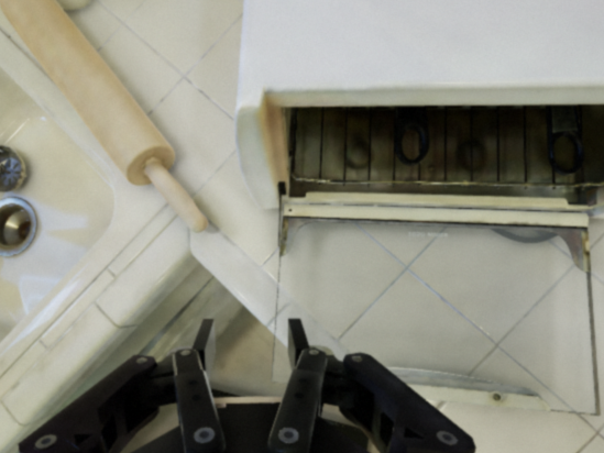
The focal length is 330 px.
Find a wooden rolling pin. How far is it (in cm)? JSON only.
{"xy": [47, 22], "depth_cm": 35.6}
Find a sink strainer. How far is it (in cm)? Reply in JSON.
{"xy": [9, 177], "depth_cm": 63.4}
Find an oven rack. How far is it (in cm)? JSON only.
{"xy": [353, 181], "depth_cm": 28.2}
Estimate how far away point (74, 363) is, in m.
0.374
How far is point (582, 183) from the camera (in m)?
0.258
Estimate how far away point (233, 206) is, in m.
0.368
